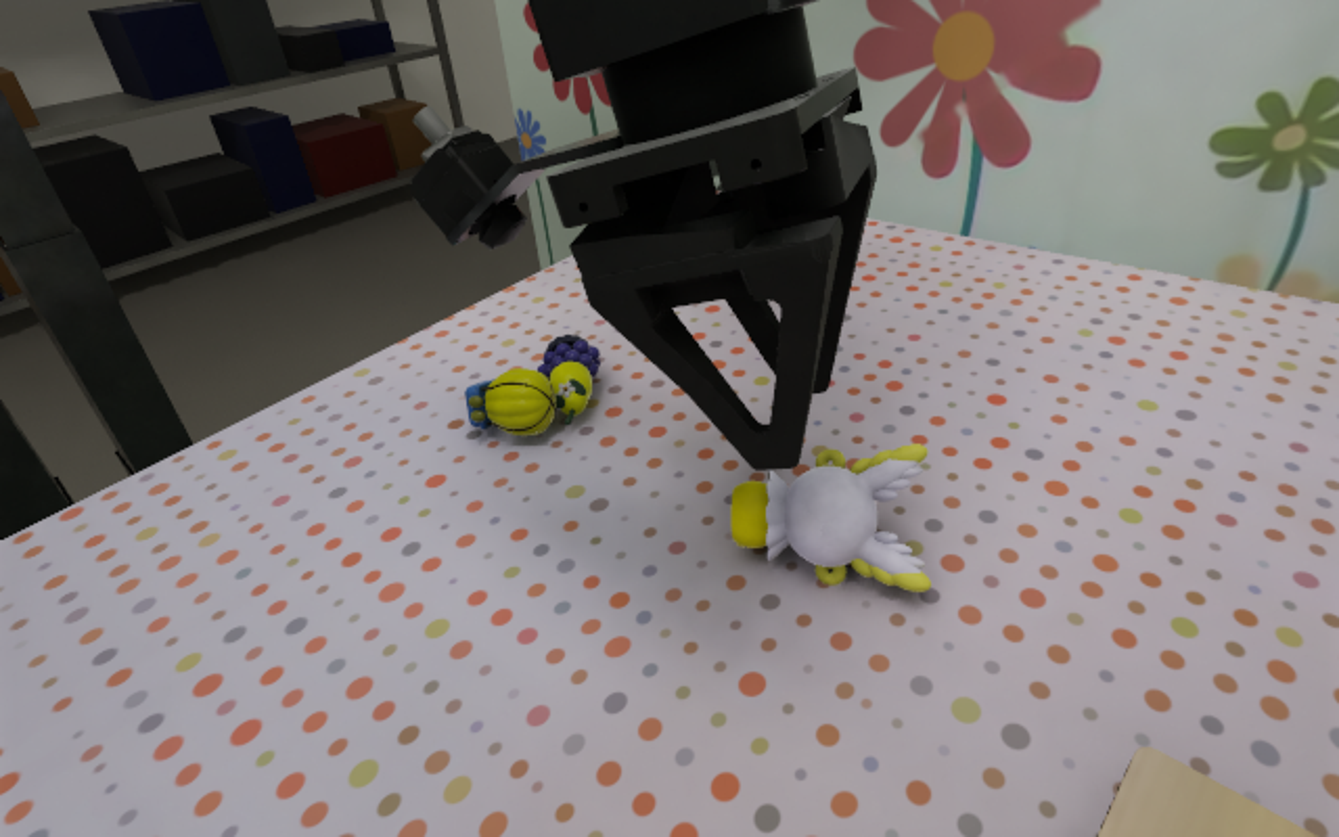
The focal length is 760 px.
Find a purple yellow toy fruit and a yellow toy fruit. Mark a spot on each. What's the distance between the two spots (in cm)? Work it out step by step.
Purple yellow toy fruit: pixel (568, 365), depth ≈ 40.0 cm
Yellow toy fruit: pixel (509, 406), depth ≈ 37.0 cm
Offset across the image ≈ 3.3 cm
Depth offset = 40.0 - 37.0 = 3.0 cm
Straight-line distance = √(offset across the image² + depth offset²) = √(3.3² + 3.0²) = 4.5 cm
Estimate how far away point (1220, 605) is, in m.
0.273
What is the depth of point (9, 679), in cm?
28.2
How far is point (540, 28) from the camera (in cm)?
18.5
